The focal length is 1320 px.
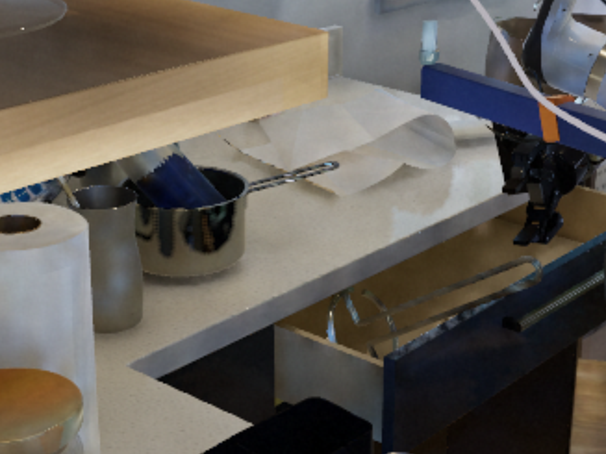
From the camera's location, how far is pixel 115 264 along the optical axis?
5.097 ft

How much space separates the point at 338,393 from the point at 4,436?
80.6 centimetres

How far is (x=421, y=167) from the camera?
2.12 m

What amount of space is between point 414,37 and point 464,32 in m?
0.20

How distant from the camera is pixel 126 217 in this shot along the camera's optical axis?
60.89 inches

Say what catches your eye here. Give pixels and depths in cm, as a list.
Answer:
- white paper sheets [315, 138]: 221.5 cm

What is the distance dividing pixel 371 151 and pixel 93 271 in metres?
0.77

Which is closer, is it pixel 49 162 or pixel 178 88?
pixel 49 162

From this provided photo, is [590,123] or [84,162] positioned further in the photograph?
[590,123]

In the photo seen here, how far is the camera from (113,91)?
2.091 ft

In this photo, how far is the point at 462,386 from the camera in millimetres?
1741

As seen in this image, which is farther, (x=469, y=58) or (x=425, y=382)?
(x=469, y=58)

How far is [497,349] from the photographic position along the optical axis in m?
1.79

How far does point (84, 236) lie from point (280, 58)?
467mm

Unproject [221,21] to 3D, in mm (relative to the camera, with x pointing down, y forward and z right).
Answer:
(-118, 761, -46)

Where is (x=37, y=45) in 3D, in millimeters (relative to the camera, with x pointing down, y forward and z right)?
(-95, 700, -138)

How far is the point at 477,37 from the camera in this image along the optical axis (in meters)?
3.08

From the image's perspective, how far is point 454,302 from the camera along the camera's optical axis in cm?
206.4
